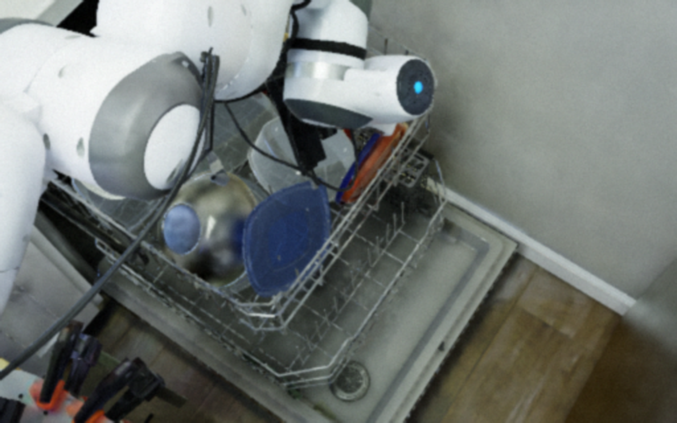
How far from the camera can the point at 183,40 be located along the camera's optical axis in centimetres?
62.6

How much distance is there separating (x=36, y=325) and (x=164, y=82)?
111.7 centimetres

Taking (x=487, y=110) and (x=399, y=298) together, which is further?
(x=399, y=298)

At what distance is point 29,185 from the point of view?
1.771ft

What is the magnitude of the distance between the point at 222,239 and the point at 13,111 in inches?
25.79

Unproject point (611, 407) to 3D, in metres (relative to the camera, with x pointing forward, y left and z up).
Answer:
(1.169, -0.414, -0.297)

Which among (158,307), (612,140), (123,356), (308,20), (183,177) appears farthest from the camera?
(123,356)

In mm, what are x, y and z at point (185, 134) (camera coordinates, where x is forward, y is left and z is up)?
(570, 113, 57)

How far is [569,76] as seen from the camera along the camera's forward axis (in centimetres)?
126.5

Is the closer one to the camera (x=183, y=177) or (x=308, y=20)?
(x=183, y=177)

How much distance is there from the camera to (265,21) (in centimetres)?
72.0

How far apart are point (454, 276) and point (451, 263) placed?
0.031m

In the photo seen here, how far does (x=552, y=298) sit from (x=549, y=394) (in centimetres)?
22.7

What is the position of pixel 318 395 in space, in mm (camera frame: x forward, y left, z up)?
(1566, 42, -374)

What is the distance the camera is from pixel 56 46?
22.86 inches

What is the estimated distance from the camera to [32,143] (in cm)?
53.8

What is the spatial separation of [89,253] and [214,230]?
608mm

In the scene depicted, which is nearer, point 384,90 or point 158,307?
point 384,90

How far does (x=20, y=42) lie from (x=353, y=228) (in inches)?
46.51

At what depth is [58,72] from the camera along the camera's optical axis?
56.5 centimetres

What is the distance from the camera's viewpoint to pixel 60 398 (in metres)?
0.957

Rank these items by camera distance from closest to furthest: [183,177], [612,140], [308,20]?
1. [183,177]
2. [308,20]
3. [612,140]

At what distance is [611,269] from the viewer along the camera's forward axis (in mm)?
1668
